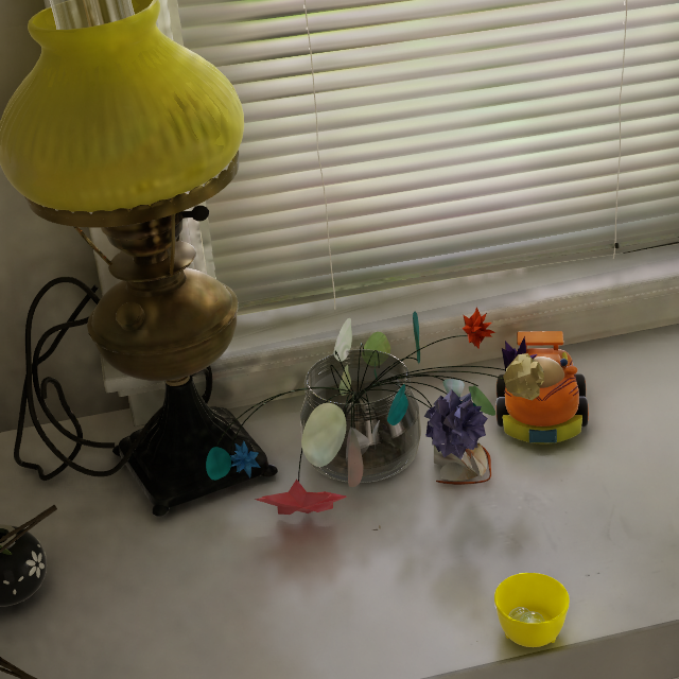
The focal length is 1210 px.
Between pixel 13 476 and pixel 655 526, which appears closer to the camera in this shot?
pixel 655 526

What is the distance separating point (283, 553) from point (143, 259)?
11.22 inches

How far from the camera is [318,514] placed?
3.626 ft

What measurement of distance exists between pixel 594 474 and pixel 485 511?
0.12 meters

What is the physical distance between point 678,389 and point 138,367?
55.4 cm

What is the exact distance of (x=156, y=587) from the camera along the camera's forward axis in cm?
103.6

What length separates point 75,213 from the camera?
94.9 centimetres

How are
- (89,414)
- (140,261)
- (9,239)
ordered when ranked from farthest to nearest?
1. (89,414)
2. (9,239)
3. (140,261)

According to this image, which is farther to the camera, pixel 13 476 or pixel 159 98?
pixel 13 476

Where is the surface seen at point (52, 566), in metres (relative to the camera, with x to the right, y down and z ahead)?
(-0.254, 0.200, 1.069)

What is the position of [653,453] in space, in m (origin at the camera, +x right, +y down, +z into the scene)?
(0.298, 0.108, 1.148)

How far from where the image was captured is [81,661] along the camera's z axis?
3.173 feet

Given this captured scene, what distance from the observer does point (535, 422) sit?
3.782ft

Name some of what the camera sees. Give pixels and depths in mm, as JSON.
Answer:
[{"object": "table lamp", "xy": [159, 328], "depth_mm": 1038}, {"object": "colourful flower decoration", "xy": [376, 435], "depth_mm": 1104}, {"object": "yellow cup", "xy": [545, 597], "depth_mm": 970}, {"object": "lamp glass shade", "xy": [172, 122], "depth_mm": 928}]

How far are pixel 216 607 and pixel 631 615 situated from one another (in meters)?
0.34

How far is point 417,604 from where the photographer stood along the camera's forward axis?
1.00 meters

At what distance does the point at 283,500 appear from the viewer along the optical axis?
1.06 m

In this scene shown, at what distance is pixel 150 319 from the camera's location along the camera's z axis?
3.415ft
